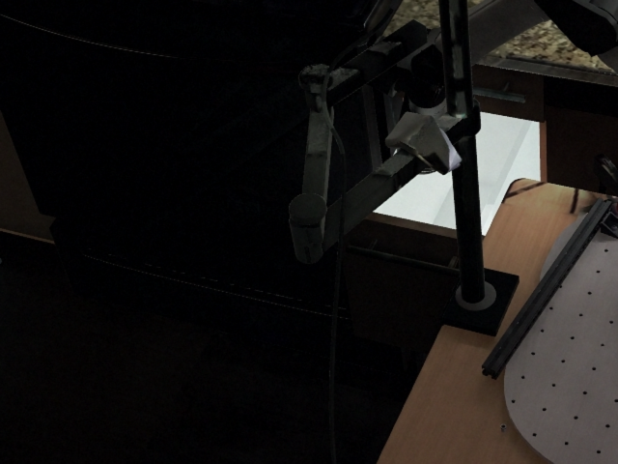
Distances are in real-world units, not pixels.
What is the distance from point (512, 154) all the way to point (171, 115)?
58.9cm

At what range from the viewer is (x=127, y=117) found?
2436mm

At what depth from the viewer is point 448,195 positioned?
2.503 meters

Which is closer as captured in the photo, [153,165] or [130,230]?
[153,165]

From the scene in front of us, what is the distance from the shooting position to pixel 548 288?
1.831 m

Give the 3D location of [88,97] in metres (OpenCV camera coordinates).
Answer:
(-0.384, -0.234, 2.440)

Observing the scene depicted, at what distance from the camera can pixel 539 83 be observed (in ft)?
7.010

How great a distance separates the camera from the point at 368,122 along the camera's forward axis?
2220mm

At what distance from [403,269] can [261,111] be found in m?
0.364

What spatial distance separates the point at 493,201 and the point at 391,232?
166 mm

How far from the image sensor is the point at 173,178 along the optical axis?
250.8cm

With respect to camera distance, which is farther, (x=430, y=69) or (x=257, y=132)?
(x=257, y=132)

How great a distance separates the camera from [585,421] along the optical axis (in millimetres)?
1703

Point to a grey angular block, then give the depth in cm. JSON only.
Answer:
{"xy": [414, 134], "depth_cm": 159.3}

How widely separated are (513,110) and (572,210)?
290 mm

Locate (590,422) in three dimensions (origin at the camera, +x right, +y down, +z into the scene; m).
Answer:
(0.341, 0.231, 1.701)

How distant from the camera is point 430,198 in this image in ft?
7.931

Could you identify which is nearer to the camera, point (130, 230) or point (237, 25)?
point (237, 25)
